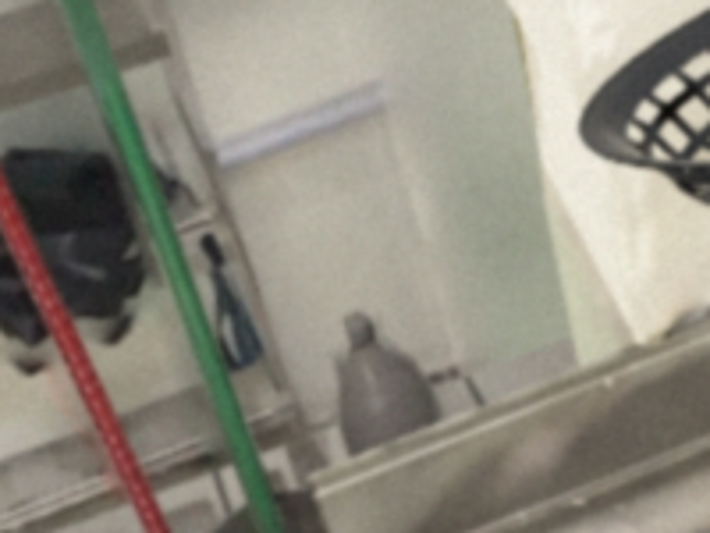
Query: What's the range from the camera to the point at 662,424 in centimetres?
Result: 58.5 cm.
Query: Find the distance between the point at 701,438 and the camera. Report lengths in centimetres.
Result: 58.8 cm.
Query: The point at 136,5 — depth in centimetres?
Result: 156.8 cm.
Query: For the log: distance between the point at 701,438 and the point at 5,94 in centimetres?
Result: 106.9 cm.
